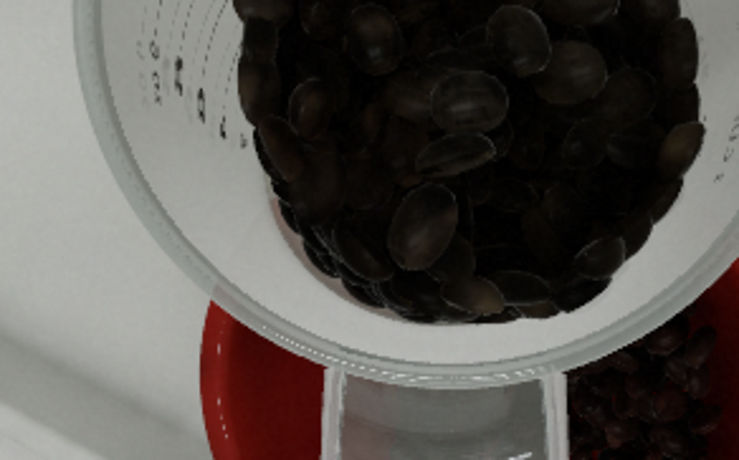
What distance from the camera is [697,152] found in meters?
0.157

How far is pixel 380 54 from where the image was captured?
0.164 metres

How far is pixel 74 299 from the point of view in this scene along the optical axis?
1.320ft

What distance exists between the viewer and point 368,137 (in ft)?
0.551

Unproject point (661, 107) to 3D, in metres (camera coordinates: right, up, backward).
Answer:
(0.042, 0.018, -0.168)

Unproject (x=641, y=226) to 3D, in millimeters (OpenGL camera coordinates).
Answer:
(37, 1, -160)

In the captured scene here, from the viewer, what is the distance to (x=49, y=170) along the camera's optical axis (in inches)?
15.35

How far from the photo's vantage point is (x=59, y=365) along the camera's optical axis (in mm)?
409

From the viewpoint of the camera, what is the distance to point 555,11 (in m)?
0.163

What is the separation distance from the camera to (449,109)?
0.155 meters

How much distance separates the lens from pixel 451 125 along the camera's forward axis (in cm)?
15.6
